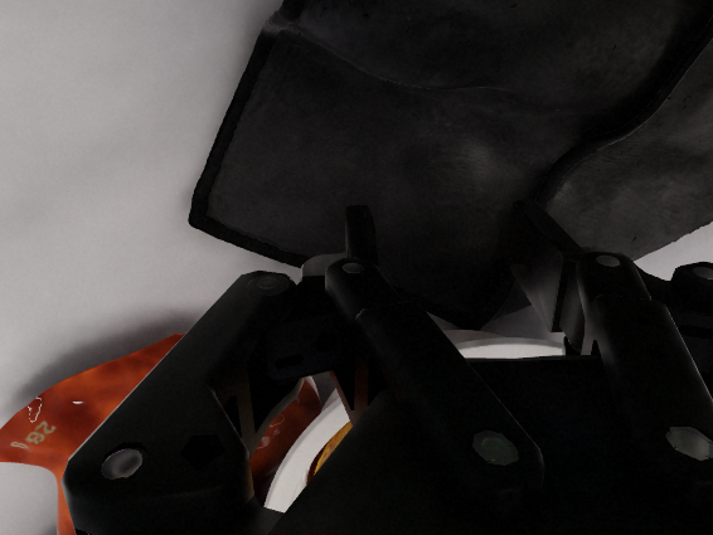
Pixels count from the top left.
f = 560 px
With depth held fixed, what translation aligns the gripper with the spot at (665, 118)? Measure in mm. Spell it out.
Right: seventy-two millimetres; up: thirty millimetres

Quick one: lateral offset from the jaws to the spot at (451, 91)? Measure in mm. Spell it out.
Right: nine millimetres

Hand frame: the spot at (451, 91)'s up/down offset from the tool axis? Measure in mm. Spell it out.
Up: thirty-six millimetres

